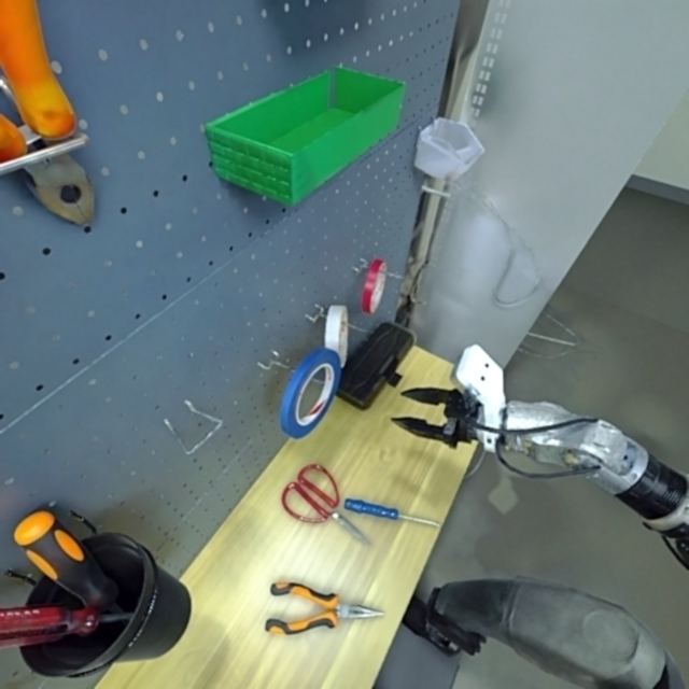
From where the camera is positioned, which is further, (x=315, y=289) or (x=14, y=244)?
(x=315, y=289)

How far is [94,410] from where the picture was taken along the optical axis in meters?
0.284

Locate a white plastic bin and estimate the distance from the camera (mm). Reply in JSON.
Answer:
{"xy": [449, 162], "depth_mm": 581}

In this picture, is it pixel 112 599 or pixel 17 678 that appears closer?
pixel 112 599

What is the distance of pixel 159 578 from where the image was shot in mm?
307

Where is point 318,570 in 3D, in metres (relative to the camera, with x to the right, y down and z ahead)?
(-0.040, 0.339, 0.564)

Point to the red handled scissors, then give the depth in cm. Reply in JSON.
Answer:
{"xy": [342, 519], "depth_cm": 60.3}

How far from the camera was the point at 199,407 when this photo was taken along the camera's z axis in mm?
401

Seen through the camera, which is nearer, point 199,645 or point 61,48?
point 61,48

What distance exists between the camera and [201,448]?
17.41 inches

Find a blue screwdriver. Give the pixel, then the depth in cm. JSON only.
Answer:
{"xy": [357, 504], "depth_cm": 60.5}

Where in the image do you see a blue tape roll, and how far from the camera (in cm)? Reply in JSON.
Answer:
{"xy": [292, 426], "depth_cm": 44.5}

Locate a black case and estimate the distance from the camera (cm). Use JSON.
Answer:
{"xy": [376, 362], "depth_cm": 77.3}

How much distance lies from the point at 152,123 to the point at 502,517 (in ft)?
4.366

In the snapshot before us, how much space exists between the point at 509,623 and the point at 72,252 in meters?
0.669

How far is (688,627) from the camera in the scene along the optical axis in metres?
1.031

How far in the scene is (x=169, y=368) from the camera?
1.099 feet

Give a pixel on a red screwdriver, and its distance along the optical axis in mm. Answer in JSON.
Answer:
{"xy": [48, 628], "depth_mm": 255}

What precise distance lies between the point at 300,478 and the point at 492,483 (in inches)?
34.33

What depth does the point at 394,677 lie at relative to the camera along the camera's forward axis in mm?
923

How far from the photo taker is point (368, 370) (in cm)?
75.9

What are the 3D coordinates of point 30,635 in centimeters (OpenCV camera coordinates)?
(-20.5, 19.1, 24.5)

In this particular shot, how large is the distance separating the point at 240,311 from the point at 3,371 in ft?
0.656
